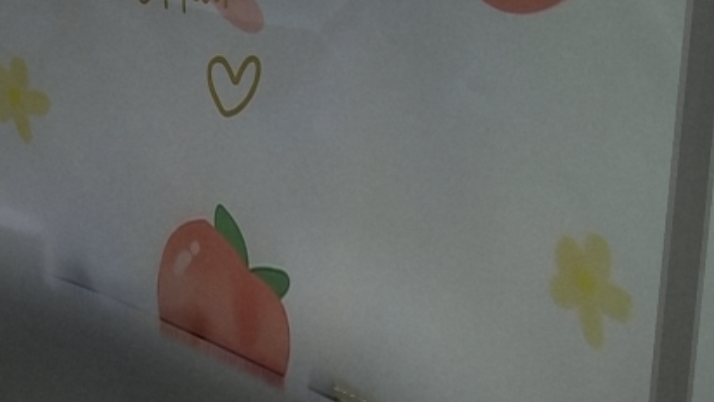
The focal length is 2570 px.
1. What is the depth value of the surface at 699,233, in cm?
140 centimeters
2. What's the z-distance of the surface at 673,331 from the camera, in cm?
141 centimeters
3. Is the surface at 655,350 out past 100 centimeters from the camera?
Yes
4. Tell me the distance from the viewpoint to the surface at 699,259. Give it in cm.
140 centimeters
